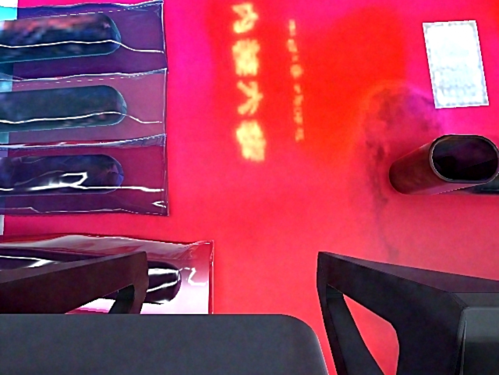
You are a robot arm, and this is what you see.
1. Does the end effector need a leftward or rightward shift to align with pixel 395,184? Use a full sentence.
Relative to the gripper, pixel 395,184 is on the right.
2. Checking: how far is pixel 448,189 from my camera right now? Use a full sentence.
Seen from the camera, pixel 448,189 lies at a depth of 165 mm.
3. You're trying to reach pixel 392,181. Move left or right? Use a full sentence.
Compared with the jaws, pixel 392,181 is off to the right.
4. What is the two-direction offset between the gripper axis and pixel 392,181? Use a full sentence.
The sideways and vertical offset from the gripper's axis to pixel 392,181 is 91 mm right and 16 mm up.
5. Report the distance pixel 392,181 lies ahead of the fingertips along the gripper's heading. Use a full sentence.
For the fingertips to be even with pixel 392,181, the arm must advance 73 mm.
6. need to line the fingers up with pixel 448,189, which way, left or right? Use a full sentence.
To grasp pixel 448,189, the jaws have to slide right.
